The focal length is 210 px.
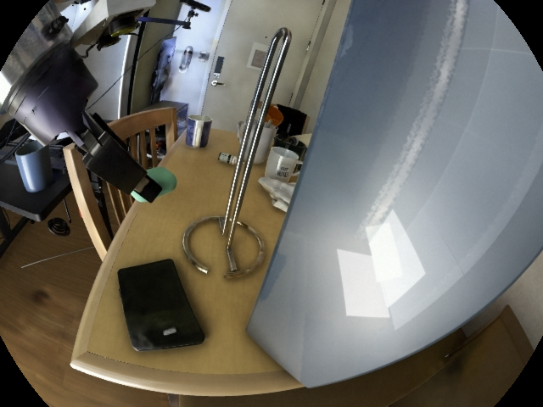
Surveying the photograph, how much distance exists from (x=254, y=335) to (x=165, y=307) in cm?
10.5

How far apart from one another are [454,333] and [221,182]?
74.1 cm

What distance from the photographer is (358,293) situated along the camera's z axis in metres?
0.100

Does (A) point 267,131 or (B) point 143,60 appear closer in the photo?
(A) point 267,131

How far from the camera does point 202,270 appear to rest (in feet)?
0.868

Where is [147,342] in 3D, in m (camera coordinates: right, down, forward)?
(-0.127, 0.142, 0.153)

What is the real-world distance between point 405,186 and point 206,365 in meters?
0.237

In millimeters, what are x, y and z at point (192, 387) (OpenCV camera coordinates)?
(-80, 187, 141)

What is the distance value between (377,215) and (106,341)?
27.6 centimetres

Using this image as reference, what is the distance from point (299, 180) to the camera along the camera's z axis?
0.110 metres

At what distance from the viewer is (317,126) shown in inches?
3.67

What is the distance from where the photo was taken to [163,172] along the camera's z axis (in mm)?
225

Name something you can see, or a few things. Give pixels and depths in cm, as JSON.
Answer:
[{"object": "chair", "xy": [124, 129], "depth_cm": 42.2}, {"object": "blue-grey cup", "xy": [41, 165], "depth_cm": 22.6}, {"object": "metal stand", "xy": [265, 107], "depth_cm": 19.8}]

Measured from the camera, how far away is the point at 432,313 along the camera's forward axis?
71mm

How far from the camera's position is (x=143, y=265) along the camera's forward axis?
0.742 ft

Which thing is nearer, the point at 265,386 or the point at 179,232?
the point at 265,386

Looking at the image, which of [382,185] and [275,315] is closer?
[382,185]

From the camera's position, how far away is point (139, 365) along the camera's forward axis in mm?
137
